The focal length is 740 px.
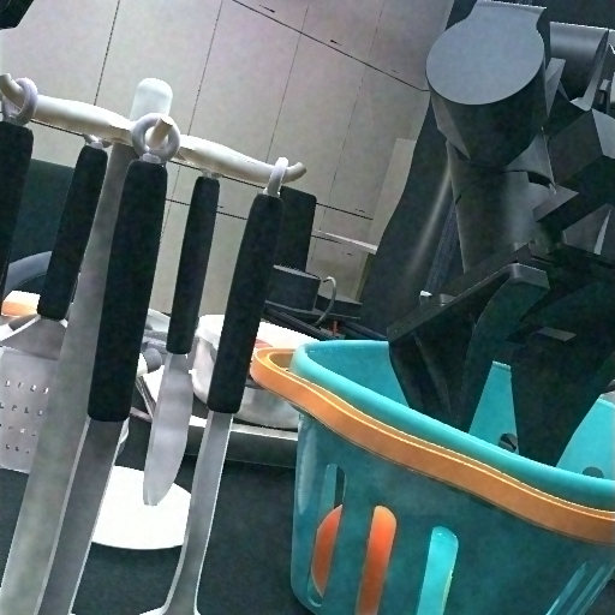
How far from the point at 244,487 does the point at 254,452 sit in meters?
0.03

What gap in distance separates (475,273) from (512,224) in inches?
1.37

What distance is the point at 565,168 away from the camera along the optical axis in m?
0.33

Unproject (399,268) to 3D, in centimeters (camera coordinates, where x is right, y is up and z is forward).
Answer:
(16.8, 7.1, 135.0)

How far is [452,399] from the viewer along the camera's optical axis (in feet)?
1.24

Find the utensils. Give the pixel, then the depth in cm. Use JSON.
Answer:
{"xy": [163, 433], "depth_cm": 26.4}

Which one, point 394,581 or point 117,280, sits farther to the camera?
point 394,581

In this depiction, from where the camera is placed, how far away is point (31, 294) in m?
0.77

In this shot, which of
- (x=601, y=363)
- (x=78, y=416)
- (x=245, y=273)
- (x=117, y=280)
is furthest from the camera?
(x=601, y=363)

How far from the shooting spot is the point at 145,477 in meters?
0.26

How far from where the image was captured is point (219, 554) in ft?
1.35

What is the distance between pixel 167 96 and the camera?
224 mm

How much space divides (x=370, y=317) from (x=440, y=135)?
0.36 metres

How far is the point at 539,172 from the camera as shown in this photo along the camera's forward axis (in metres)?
0.41

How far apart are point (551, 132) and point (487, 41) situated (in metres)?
0.11

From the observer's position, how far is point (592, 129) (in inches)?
12.60

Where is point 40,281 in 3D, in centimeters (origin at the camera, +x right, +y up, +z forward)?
(-49.2, 4.8, 136.1)

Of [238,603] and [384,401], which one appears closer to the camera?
[384,401]
